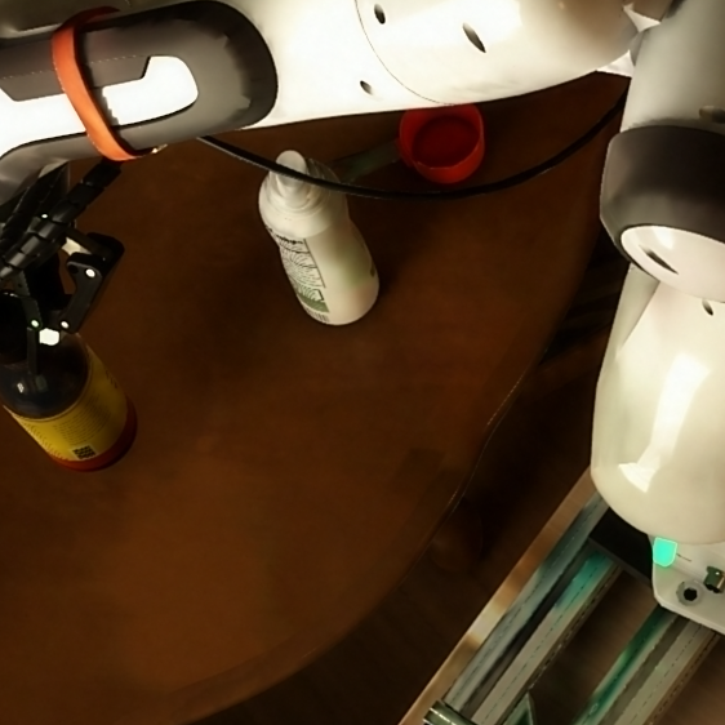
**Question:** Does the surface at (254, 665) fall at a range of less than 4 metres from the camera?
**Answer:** yes

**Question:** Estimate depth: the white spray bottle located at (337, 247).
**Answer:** 1.97 metres

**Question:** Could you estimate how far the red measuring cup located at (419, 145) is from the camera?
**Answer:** 2.12 metres

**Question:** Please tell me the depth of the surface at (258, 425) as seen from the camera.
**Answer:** 2.08 metres

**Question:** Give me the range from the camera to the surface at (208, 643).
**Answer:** 2.04 metres

